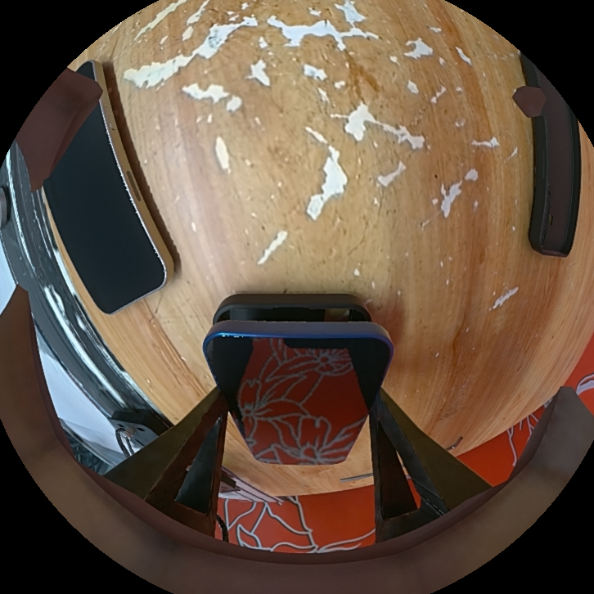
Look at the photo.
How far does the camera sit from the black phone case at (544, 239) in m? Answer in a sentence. It's roughly 0.083 meters from the lens.
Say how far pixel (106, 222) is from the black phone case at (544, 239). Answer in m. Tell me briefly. Just about 0.263 meters.
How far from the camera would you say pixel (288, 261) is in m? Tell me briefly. About 0.099 meters.
